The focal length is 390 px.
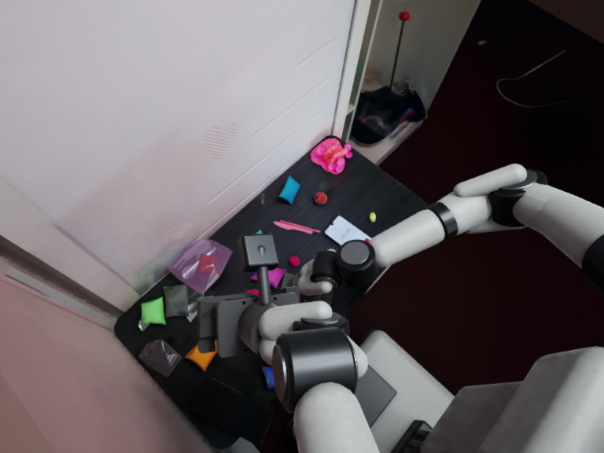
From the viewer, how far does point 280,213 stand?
1.021 m

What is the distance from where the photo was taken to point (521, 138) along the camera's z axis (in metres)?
2.051

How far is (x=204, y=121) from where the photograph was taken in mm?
678

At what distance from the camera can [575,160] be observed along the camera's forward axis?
6.588ft

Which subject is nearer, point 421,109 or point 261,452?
point 261,452

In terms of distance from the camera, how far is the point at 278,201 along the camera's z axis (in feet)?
3.395

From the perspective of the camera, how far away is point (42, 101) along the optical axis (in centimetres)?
44.0

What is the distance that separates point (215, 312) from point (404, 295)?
4.383 ft

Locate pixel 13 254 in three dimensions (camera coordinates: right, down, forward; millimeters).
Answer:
(-453, 44, 608)

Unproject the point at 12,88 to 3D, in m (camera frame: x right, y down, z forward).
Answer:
(-0.305, -0.146, 0.408)

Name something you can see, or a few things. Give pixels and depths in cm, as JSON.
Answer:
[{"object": "black flat case", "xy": [245, 415], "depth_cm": 80.8}, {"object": "dark grey packet", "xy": [178, 299], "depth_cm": 90.1}, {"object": "blue rectangular packet", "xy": [291, 192], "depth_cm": 101.4}, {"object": "clear plastic bag", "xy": [167, 356], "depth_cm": 82.9}, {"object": "translucent purple plastic bag", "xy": [189, 268], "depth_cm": 90.2}]

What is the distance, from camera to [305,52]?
2.530ft

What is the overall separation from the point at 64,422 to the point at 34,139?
32.0cm

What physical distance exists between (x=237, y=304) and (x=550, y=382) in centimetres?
37.4

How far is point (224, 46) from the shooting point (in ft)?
1.958

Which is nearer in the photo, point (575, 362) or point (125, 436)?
point (575, 362)

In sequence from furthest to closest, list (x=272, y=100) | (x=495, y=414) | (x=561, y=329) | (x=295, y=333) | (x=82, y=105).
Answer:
(x=561, y=329)
(x=272, y=100)
(x=495, y=414)
(x=82, y=105)
(x=295, y=333)

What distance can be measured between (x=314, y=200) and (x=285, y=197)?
0.259 feet
